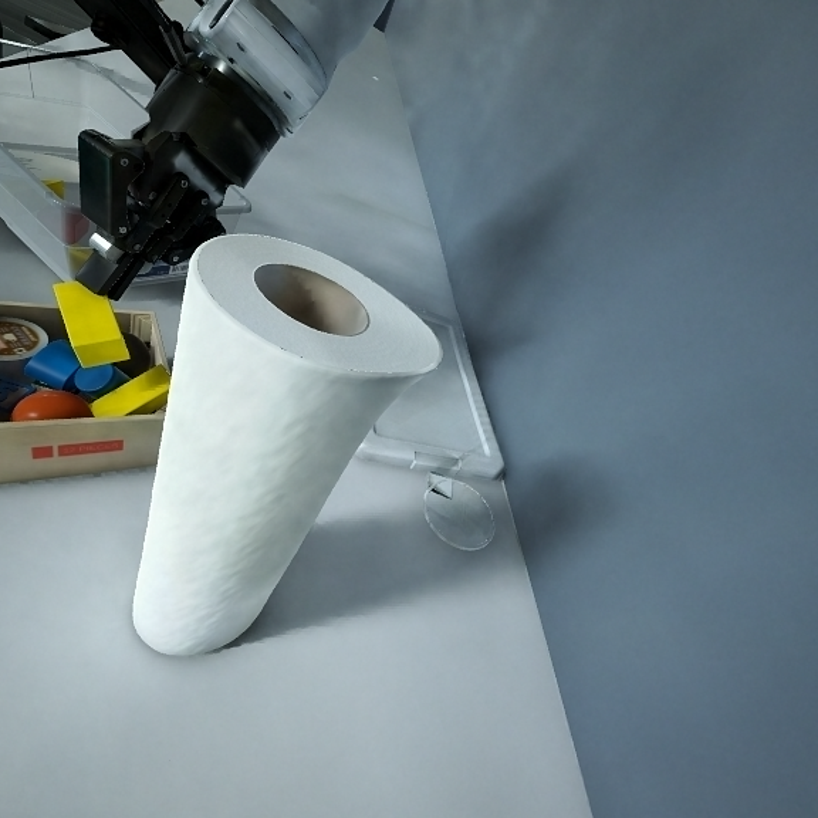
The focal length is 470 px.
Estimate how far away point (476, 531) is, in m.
0.520
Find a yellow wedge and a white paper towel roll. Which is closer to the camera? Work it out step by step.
Yellow wedge: pixel (81, 306), depth ~ 33.4 cm
White paper towel roll: pixel (267, 452), depth ~ 19.1 cm
Comparison: 19.1 < 33.4
Closer: white paper towel roll
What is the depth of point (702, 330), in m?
0.393
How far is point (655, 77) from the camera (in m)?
0.526
